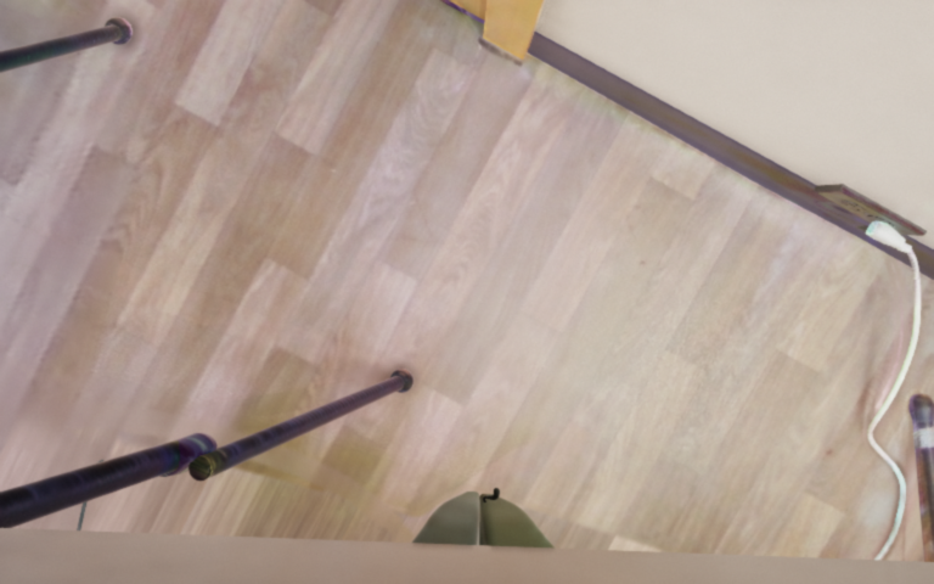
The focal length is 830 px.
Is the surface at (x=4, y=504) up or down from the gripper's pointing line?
down
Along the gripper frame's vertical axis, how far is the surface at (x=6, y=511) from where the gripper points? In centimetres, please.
down: 13.5
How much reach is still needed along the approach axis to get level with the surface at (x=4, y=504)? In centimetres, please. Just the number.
30.1
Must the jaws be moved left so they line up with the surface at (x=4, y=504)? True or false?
true
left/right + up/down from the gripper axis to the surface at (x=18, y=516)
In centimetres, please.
left: 27.8 / down: 14.2
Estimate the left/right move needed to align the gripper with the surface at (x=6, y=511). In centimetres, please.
left: 28.1
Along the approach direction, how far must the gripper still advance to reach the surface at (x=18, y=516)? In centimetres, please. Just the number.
30.7
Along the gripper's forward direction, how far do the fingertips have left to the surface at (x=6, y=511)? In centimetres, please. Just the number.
30.0
